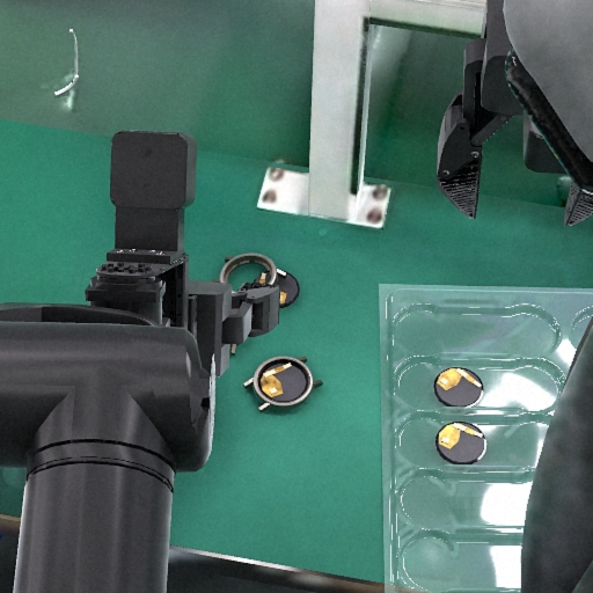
line length the spot at column 500, row 99 to the dark grey disc seen at column 446, row 386: 34cm
farther object (the dark grey disc seen at column 446, row 386 | the spot at column 46, row 20): the spot at column 46, row 20
the metal ring seen at column 235, row 261 observed depth: 130cm
distance from the spot at column 46, row 20 to the metal ring seen at column 235, row 261: 32cm
the spot at column 500, row 99 depth from viewpoint: 95cm
depth at the spot at column 217, row 139: 138cm
